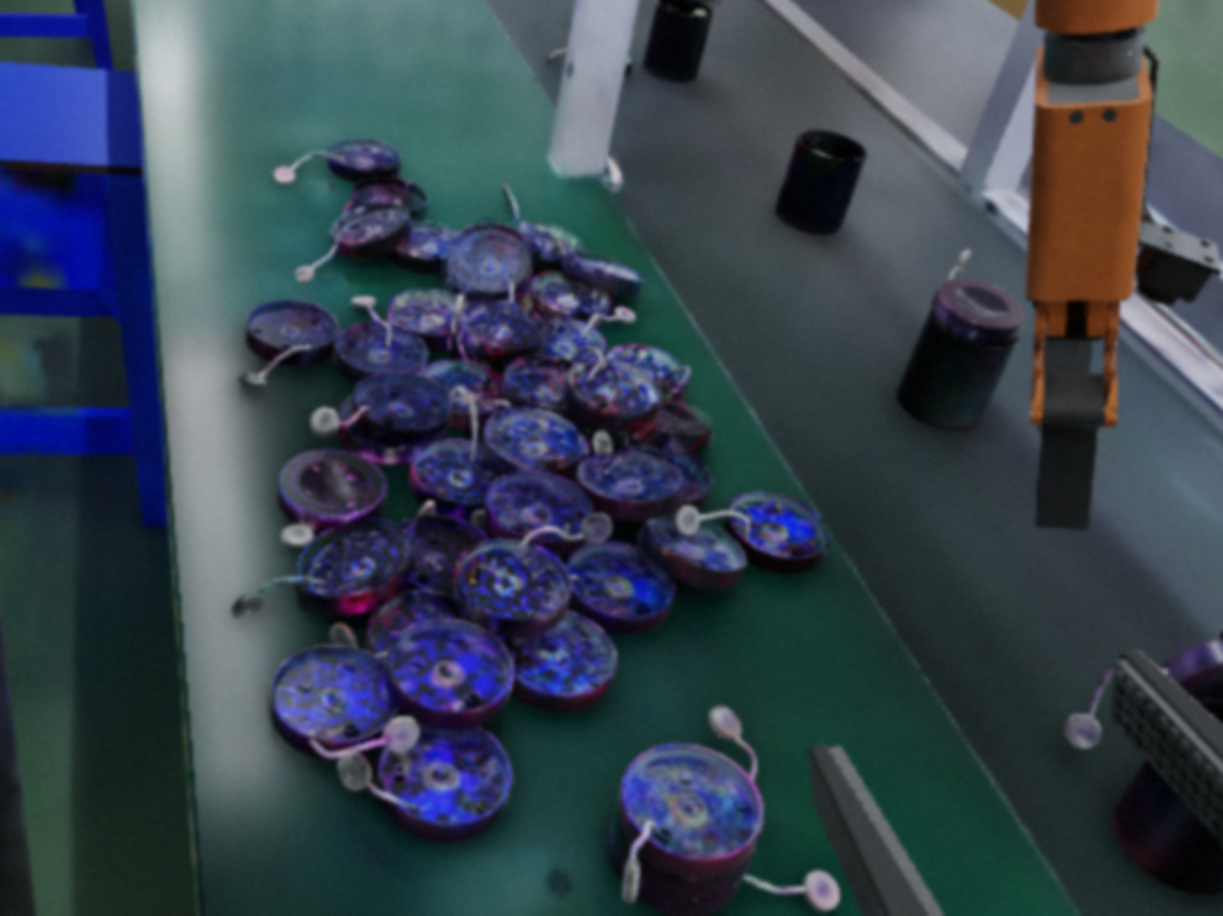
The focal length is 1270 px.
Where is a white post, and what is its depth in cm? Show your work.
Pixel: (588, 129)
Edge pixels: (562, 79), (621, 91)
Span in the image = √((621 - 562)² + (91 - 79)²) = 60 px
True span ≈ 5.1 cm
Depth = focal length · true span / span in the image = 1270 · 5.1 / 60 = 108.0 cm
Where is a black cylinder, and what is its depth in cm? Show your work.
Pixel: (955, 379)
Edge pixels: (911, 354), (995, 390)
Span in the image = √((995 - 911)² + (390 - 354)²) = 91 px
True span ≈ 6.1 cm
Depth = focal length · true span / span in the image = 1270 · 6.1 / 91 = 85.1 cm
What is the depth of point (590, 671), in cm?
63.9
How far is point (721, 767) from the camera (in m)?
0.563
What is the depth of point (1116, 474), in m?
0.886
